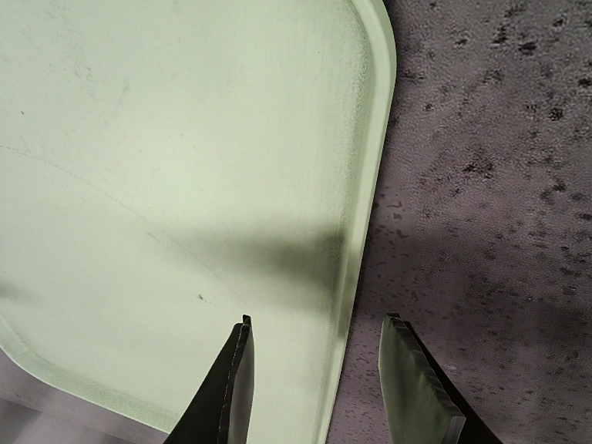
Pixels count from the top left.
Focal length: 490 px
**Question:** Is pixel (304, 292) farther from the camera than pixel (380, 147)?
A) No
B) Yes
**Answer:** B)

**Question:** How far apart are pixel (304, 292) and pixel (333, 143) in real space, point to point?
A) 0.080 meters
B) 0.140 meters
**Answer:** A)

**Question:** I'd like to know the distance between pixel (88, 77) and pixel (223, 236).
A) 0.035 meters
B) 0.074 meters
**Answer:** B)

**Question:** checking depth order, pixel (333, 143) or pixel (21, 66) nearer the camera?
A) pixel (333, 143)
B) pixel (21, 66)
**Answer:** A)

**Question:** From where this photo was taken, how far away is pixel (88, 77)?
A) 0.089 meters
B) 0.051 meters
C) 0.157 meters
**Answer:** C)

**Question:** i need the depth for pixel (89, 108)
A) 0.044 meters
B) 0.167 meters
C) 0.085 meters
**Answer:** B)

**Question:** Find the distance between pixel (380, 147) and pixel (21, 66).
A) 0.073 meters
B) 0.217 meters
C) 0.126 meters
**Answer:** C)

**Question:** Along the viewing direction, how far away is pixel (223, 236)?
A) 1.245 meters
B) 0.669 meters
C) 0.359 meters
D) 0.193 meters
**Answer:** D)

